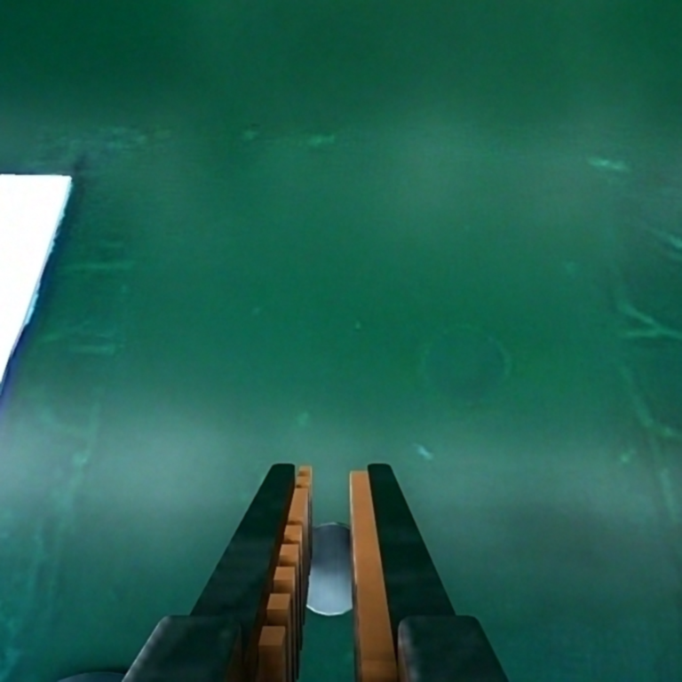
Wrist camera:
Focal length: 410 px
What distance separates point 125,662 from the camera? Around 11 cm.
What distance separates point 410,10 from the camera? Around 18 cm.
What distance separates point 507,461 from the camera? Around 12 cm.
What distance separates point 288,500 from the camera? Around 6 cm.
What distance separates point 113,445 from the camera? Around 12 cm.
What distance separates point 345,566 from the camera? Around 7 cm.
